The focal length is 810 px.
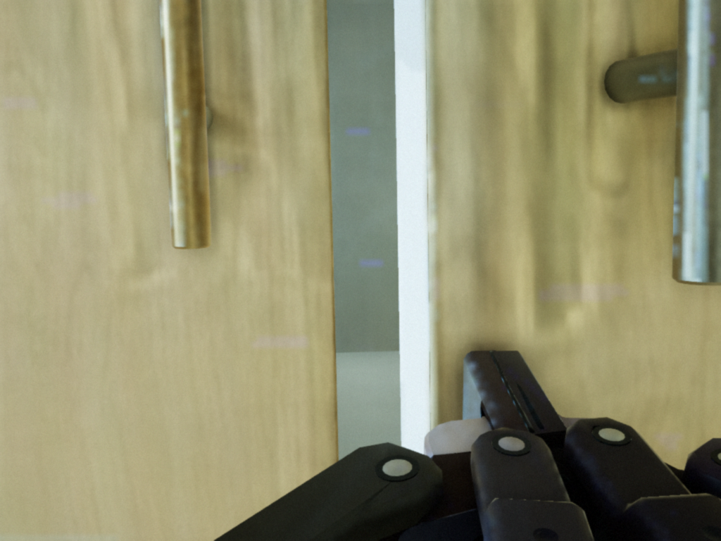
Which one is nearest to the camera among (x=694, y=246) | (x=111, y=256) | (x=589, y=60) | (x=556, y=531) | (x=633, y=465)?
(x=556, y=531)

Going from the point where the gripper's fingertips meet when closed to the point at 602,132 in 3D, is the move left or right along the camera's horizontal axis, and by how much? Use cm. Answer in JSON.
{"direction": "right", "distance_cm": 2.4}

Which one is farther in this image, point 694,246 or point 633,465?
point 694,246

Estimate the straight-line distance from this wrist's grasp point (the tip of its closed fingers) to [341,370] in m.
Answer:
0.36

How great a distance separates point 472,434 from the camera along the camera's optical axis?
0.441ft

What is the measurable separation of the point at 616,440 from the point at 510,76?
0.08 meters

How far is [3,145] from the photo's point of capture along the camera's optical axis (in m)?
0.27

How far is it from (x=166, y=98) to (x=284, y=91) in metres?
0.04

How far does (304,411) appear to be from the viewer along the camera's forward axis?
0.925 ft

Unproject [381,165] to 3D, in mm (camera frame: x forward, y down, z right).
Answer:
(564, -73, 14)

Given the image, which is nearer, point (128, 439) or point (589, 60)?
point (589, 60)

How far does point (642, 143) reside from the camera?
0.581ft

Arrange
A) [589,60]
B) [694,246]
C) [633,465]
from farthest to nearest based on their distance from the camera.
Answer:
1. [589,60]
2. [694,246]
3. [633,465]

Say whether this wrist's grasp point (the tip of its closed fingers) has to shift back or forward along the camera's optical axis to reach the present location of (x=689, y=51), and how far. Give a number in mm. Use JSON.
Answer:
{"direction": "back", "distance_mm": 22}

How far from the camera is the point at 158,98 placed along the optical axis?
267mm

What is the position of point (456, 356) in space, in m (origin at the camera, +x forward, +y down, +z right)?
(0.168, 0.018, 0.020)

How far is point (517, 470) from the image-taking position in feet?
0.37

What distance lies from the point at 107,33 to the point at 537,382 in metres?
0.19

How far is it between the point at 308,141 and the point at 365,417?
0.20 metres

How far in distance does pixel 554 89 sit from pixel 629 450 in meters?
0.08

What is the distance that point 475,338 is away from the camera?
169 mm

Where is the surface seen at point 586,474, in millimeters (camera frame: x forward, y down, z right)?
(114, 29, 32)

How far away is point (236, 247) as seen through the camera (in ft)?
0.90

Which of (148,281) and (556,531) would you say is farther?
(148,281)

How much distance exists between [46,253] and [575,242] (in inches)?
7.08

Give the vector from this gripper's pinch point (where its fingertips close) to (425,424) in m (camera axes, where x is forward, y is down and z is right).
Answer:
(0.004, 0.007, -0.014)

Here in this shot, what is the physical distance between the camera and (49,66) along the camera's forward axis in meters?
0.27
